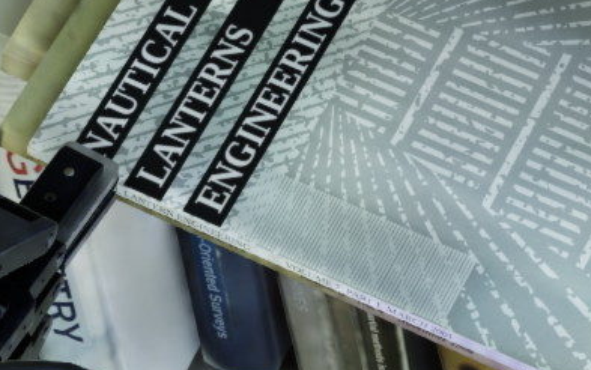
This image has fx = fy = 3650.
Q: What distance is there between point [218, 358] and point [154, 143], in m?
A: Around 0.48 m.
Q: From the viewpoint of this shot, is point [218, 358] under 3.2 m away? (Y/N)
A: Y.
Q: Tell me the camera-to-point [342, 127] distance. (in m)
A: Around 1.24 m.
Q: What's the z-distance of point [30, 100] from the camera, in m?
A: Around 1.24 m.
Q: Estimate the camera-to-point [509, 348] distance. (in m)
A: Around 1.19 m.
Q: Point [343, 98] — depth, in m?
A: Around 1.24 m.
